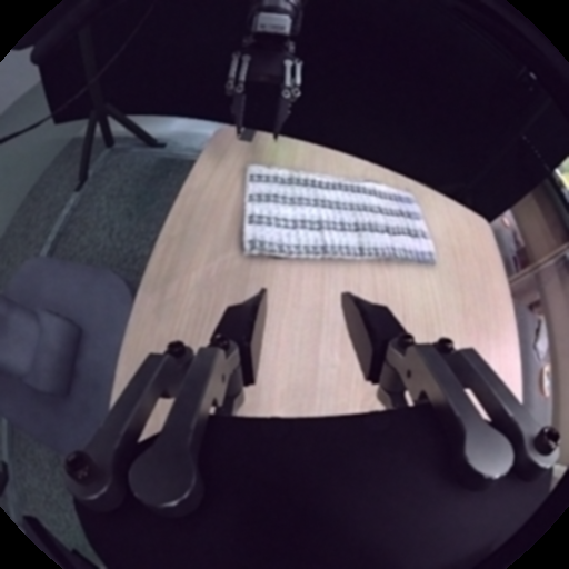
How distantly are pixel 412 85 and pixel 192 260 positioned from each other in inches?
51.88

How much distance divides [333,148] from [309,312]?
1304 millimetres

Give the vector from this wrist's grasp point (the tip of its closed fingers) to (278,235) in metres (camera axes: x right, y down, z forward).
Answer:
(-0.018, -0.061, 0.137)

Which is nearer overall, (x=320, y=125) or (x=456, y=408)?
(x=456, y=408)

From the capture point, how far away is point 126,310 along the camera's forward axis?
21.79 inches

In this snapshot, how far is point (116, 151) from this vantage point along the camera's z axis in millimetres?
1041

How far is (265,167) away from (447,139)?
1.338m

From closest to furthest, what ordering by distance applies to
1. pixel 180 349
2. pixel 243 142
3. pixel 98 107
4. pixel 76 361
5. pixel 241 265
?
pixel 180 349 → pixel 241 265 → pixel 243 142 → pixel 76 361 → pixel 98 107

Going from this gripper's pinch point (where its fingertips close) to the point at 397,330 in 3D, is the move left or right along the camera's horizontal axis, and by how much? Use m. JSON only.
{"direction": "right", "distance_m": 0.028}

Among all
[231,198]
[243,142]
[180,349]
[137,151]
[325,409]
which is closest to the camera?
[180,349]

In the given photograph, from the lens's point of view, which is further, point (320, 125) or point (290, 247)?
point (320, 125)

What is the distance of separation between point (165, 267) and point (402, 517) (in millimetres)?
258

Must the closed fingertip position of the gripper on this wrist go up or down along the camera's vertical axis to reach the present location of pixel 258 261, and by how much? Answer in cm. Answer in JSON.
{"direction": "up", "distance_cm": 3.0}

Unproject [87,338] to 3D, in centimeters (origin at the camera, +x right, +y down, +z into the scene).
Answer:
(-50.4, 13.8, 48.4)

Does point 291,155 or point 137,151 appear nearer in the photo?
point 291,155

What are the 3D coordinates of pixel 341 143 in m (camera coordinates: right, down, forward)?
(0.322, -0.791, 1.219)

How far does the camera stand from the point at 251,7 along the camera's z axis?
18.7 cm

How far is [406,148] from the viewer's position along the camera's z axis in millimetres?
1163

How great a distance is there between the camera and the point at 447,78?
73.3 cm

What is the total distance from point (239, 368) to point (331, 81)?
4.296 ft

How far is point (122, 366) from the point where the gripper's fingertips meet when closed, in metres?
0.181

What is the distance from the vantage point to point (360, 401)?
0.221 meters

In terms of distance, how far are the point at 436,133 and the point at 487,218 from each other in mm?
543

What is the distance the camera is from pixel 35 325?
1.172 ft

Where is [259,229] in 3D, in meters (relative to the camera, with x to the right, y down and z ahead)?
(-0.027, -0.060, 0.266)

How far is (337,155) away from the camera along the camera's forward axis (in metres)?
0.366

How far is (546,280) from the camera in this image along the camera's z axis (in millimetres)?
890
